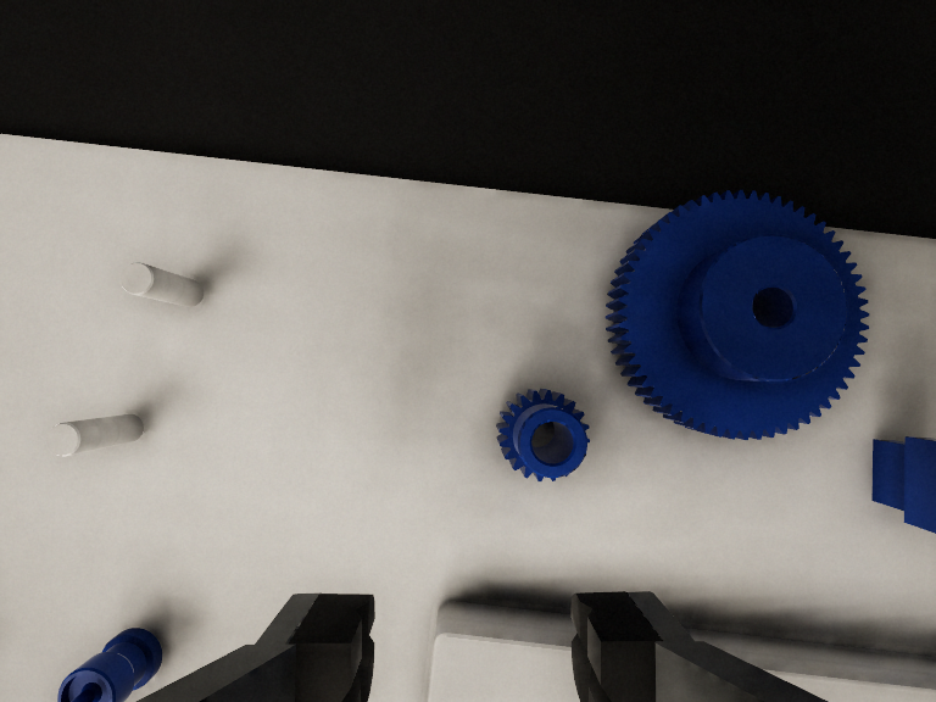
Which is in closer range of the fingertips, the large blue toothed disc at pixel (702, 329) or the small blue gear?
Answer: Should be the small blue gear.
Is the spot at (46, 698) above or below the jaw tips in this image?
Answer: The spot at (46, 698) appears below the jaw tips in the image.
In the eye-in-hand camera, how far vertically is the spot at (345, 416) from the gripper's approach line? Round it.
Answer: Jog 4 cm up.
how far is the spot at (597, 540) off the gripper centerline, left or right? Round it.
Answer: 3 cm right, roughly.
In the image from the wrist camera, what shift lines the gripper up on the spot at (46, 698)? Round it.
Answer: 11 cm left and 4 cm down, then it's aligned.
